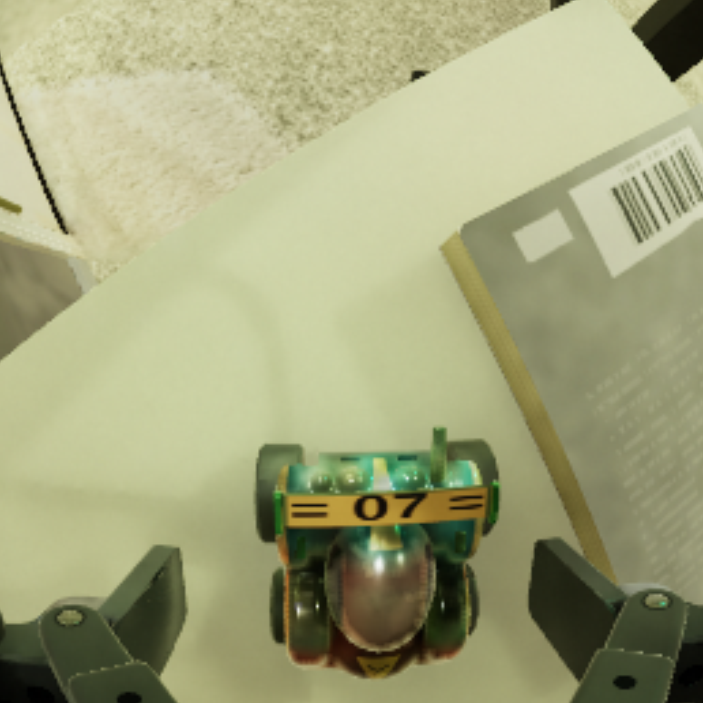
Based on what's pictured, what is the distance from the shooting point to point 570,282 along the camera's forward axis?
0.127 meters

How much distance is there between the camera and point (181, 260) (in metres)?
0.153

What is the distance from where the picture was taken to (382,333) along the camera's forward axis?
157 millimetres

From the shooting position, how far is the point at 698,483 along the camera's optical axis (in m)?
0.131

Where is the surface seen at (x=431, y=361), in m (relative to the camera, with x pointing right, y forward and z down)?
(0.025, 0.157, 0.003)

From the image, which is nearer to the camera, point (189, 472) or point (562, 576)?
point (562, 576)

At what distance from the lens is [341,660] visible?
0.129 m

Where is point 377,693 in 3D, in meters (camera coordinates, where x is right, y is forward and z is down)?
(0.010, 0.160, 0.126)

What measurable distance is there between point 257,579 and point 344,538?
0.055 metres

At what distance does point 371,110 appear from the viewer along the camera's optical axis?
155 mm

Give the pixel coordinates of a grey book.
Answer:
[617,333]

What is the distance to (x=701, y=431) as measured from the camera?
0.131 m

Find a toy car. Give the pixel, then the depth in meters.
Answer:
(388, 538), 0.116 meters

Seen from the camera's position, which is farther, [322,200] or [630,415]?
[322,200]

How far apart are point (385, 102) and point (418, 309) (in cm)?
7.0

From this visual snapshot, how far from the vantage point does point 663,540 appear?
5.13 inches

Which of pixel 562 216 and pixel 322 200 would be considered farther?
pixel 322 200

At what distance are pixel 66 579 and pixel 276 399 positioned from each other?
4.15 inches

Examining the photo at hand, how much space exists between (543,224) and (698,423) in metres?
0.079
